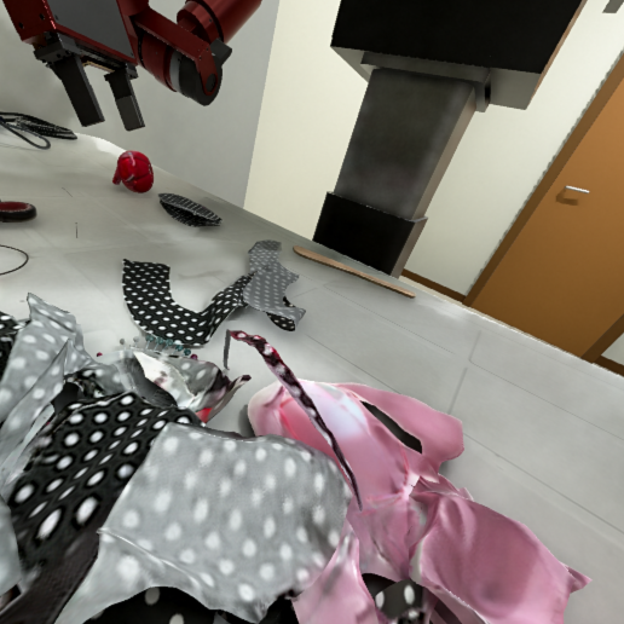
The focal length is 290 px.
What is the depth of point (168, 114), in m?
0.869
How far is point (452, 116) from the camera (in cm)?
40.6
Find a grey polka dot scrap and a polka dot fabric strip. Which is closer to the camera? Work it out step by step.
Grey polka dot scrap: pixel (246, 543), depth ≈ 8.2 cm
Polka dot fabric strip: pixel (266, 300), depth ≈ 22.5 cm
Depths: 8.2 < 22.5
Closer to the camera: grey polka dot scrap
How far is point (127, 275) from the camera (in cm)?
22.6
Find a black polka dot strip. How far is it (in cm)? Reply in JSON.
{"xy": [142, 294], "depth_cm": 20.8}
